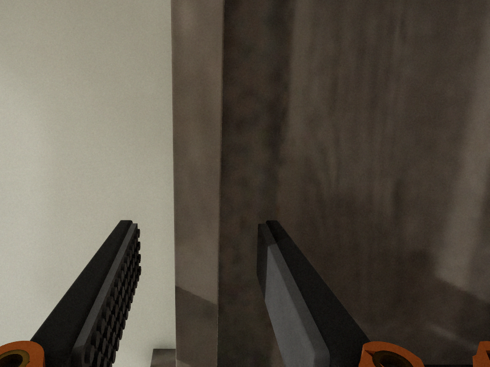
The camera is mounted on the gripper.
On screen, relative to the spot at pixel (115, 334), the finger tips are higher.
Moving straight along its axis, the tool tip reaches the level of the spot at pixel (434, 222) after 38 mm.
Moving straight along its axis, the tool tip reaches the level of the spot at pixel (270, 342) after 44 mm.
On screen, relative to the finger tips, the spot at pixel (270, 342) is lower.
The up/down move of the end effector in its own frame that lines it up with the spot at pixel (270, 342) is 76 mm down.
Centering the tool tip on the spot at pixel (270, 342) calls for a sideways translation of 38 mm right.
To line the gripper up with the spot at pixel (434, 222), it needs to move 113 mm right.
